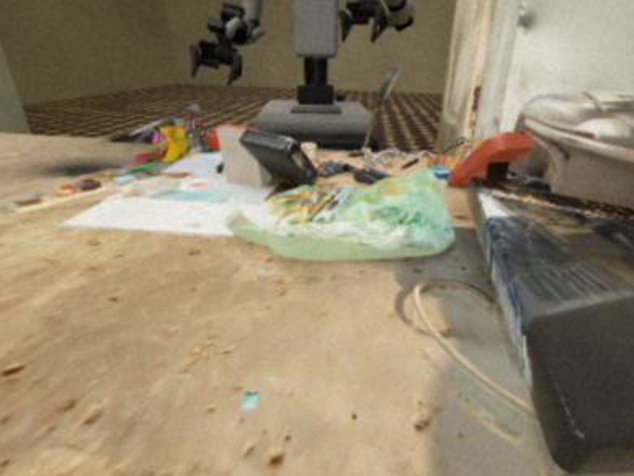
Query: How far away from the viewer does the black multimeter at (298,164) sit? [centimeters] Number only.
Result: 66.6
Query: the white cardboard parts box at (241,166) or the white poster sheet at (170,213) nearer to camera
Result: white poster sheet
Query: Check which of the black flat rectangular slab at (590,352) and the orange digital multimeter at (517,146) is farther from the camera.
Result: orange digital multimeter
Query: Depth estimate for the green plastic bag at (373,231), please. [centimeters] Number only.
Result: 54.4
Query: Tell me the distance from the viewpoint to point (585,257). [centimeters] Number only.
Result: 40.8
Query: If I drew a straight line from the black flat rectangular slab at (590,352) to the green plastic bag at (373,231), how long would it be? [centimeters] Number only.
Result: 31.6
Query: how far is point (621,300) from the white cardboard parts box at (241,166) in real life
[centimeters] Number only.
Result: 67.4
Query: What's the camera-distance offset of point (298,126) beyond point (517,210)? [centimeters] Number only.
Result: 79.4
